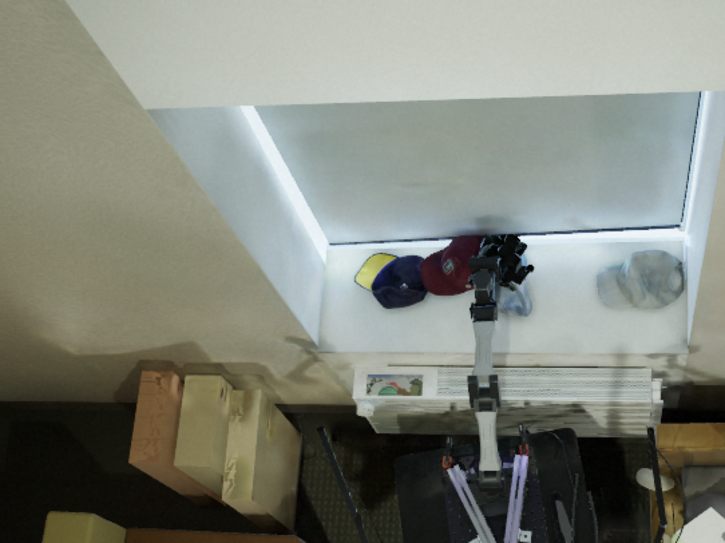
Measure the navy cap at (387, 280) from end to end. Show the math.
Real span: about 23.2 cm
Endpoints: (354, 280), (422, 280)
Apparent span = 422 - 354 = 68 px
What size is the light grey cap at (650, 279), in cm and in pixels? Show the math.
Real span: about 28.6 cm
Endpoints: (596, 279), (684, 279)
Apparent span = 684 - 596 = 88 px
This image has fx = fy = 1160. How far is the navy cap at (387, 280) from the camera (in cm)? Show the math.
Depth = focal length * real span / apparent span = 1160 * 23.2 / 68 = 395.8 cm
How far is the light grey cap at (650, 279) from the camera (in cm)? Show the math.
Depth = focal length * real span / apparent span = 1160 * 28.6 / 88 = 377.0 cm
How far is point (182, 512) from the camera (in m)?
4.605
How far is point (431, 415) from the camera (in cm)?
415.2
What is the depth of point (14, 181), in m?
2.833
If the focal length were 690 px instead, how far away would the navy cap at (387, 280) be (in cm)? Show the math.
Depth = focal length * real span / apparent span = 690 * 23.2 / 68 = 235.4 cm
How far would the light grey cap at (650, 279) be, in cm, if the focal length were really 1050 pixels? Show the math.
Depth = focal length * real span / apparent span = 1050 * 28.6 / 88 = 341.2 cm
